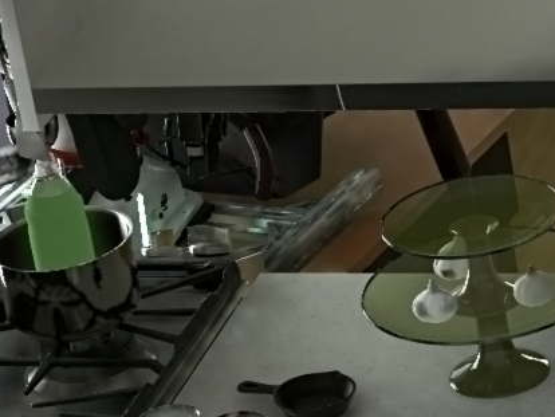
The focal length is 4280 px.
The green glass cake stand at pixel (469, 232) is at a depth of 15.5 feet.
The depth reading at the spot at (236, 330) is 16.6 feet.
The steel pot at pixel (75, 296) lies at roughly 16.3 feet from the camera.
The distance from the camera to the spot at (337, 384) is 16.0 feet.
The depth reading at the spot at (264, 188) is 18.2 feet.
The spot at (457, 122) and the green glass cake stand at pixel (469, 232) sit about 3.8 feet from each other.
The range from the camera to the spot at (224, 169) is 18.6 feet.
